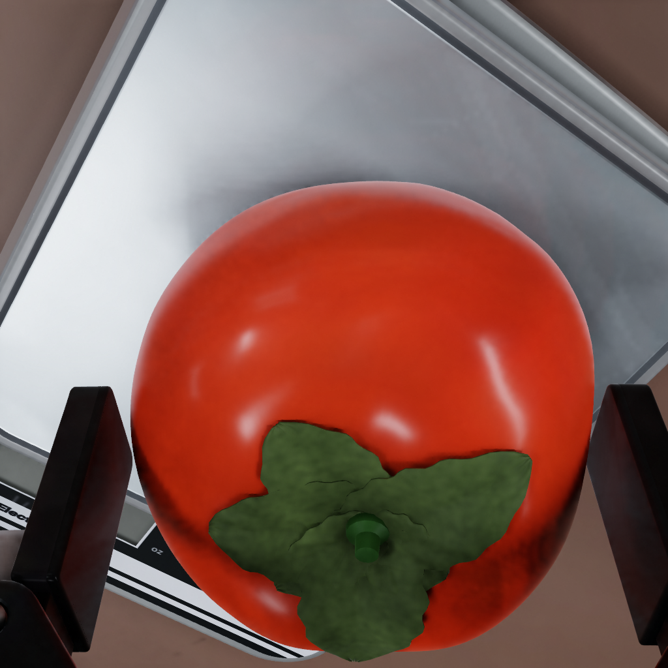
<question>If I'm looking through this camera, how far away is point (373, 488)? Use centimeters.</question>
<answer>Approx. 12.3 cm</answer>
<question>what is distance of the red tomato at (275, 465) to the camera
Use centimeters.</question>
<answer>Approx. 11.9 cm</answer>
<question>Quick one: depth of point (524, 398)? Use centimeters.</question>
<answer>Approx. 11.7 cm</answer>
